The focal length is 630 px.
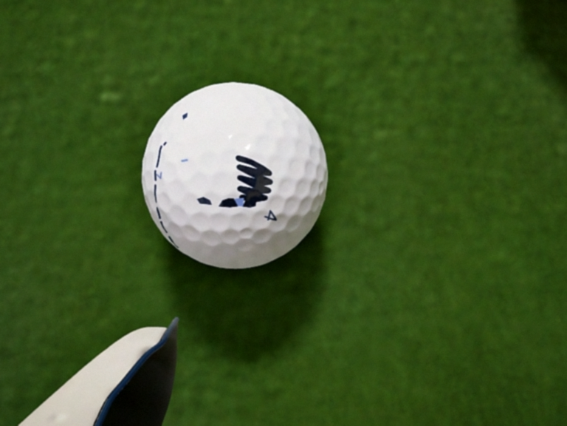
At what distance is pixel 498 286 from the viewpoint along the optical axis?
166 mm

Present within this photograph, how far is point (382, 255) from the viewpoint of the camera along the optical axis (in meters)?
0.167

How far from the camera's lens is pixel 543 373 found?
164 mm

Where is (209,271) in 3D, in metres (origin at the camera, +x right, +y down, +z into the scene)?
(-0.020, 0.015, 0.168)

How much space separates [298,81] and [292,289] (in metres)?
0.056

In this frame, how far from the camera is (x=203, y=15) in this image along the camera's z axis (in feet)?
0.563

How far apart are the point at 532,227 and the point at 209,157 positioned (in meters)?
0.091

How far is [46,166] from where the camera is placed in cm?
17.0

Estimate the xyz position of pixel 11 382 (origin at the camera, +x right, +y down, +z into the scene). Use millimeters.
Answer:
(-72, 45, 167)

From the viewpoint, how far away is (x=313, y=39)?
0.560 feet

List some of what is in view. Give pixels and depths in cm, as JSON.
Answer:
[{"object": "white golf ball", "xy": [227, 146], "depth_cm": 12.7}]

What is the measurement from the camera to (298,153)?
0.132 m

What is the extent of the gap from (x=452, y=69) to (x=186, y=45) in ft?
0.237

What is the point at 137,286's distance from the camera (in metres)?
0.168

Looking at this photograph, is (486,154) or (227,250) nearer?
(227,250)

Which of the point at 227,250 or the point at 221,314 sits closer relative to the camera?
the point at 227,250

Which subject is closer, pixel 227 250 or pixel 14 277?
pixel 227 250

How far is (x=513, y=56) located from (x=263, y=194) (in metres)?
0.087
